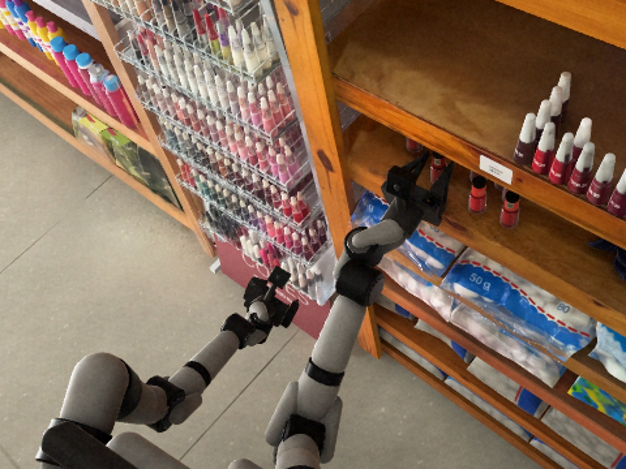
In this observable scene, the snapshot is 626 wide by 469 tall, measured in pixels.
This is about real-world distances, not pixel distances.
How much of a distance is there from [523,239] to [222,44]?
59.1 centimetres

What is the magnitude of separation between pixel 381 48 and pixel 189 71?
16.16 inches

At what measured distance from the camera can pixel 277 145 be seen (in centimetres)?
139.4

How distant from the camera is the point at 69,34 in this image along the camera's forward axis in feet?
7.512

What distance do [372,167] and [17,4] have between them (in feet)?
4.888

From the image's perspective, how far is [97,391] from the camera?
96.2 cm

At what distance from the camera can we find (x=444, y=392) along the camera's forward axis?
185.0 cm

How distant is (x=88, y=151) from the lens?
2545mm

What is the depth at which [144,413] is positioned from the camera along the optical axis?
1.111 meters

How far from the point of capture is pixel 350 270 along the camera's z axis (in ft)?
3.502

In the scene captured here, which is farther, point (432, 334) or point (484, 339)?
point (432, 334)

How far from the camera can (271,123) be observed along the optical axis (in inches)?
48.89

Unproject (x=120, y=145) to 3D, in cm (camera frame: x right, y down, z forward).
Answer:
(-63.7, -29.6, 222.1)

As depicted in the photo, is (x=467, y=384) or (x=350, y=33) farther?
(x=467, y=384)

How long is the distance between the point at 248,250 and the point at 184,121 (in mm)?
507

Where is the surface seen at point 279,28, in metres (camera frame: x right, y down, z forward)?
(-0.053, -0.332, 1.082)

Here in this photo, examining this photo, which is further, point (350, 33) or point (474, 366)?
point (474, 366)
